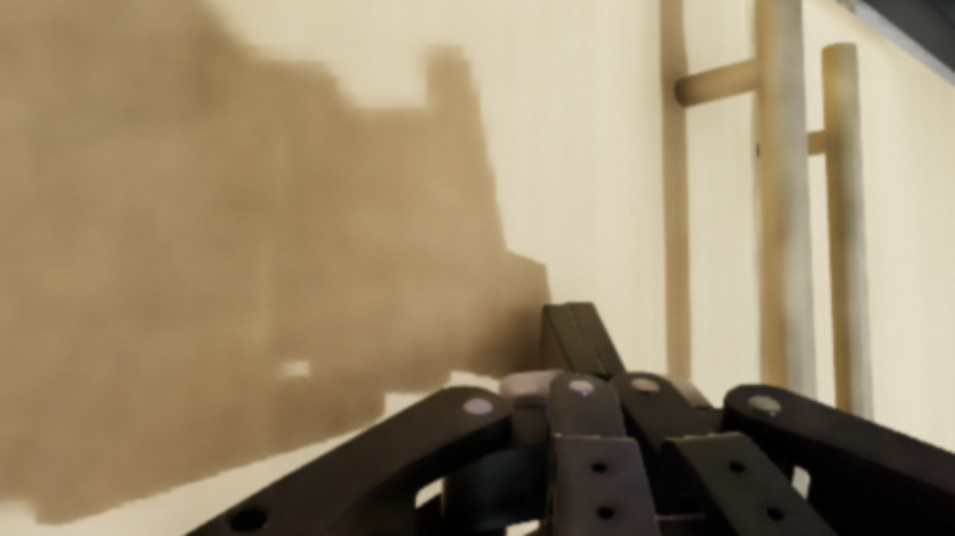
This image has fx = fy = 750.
<question>Can you confirm the surface at column 502, row 12 lies to the right of the end effector?</question>
<answer>No</answer>
<question>If the jaws kept going straight ahead, would they pass within 3 cm of the surface at column 450, row 124?</question>
<answer>No</answer>
<question>is the surface at column 801, row 248 on the gripper's right side</question>
<answer>Yes</answer>
<question>At what distance from the camera does the surface at column 502, row 12 appear? [cm] Digits only.</question>
<answer>17.6</answer>
<question>In the approach direction, what's the distance between the fingertips and the surface at column 450, row 124? [cm] Digits only.</question>
<answer>0.7</answer>
